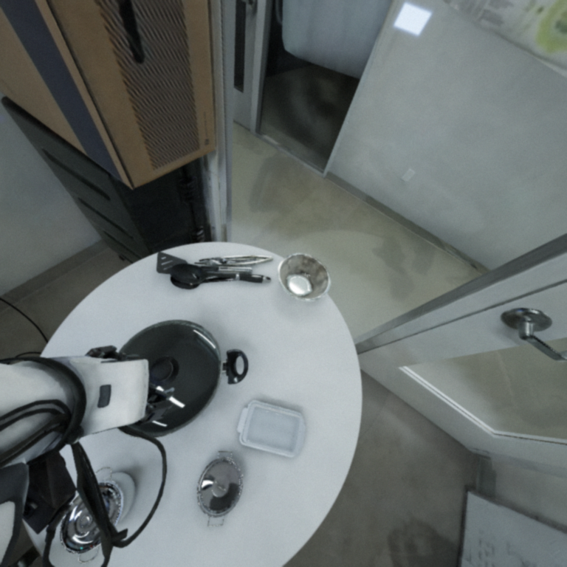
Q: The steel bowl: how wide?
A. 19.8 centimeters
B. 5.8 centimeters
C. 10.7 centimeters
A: A
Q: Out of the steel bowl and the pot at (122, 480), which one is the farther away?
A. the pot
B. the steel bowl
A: B
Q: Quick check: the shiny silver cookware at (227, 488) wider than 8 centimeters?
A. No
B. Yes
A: B
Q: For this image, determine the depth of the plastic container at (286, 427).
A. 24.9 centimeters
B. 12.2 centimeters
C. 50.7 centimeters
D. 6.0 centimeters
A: C
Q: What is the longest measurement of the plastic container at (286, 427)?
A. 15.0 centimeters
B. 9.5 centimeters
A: A
